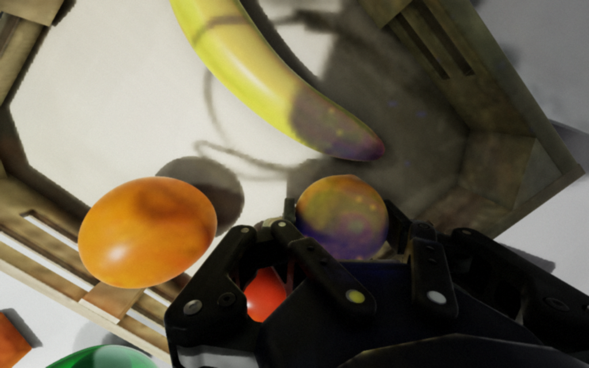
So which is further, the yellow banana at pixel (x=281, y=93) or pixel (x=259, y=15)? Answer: Pixel (x=259, y=15) is further.
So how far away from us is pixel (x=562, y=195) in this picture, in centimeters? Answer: 18.8 cm or so.
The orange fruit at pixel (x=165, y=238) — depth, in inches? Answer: 5.0 in.
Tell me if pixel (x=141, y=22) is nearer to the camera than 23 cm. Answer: yes
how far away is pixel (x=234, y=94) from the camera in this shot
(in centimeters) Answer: About 13.3 cm from the camera.
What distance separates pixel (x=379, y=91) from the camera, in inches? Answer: I'd estimate 6.3 in.
